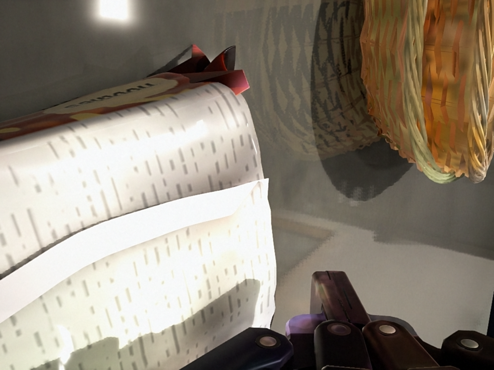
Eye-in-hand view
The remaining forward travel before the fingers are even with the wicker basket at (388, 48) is 12.5 cm.
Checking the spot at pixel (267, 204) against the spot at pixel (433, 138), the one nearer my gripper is the spot at pixel (267, 204).
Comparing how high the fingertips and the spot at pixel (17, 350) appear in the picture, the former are higher.
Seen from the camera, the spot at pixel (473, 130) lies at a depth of 25.4 cm.
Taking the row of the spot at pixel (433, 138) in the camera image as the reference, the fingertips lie below it.
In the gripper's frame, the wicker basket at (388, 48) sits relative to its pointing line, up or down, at 8.7 cm up.
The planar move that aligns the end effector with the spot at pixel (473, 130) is 9.2 cm to the right and 4.5 cm up.
